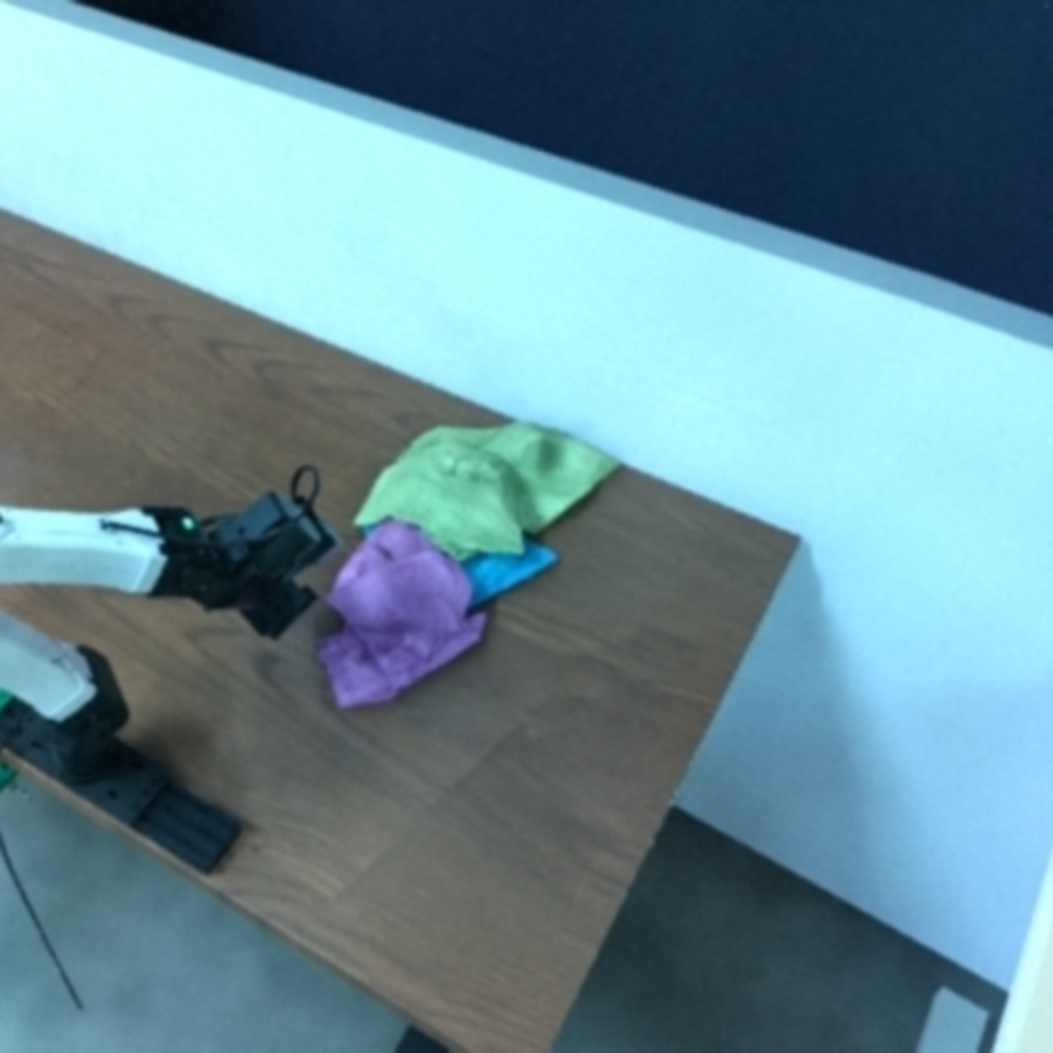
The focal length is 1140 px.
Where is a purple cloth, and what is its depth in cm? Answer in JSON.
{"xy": [408, 632], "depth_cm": 133.5}
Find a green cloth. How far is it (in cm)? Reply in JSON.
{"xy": [520, 476], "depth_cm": 150.2}
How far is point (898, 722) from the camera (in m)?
1.608
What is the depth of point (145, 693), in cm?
131.5
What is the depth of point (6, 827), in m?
2.003
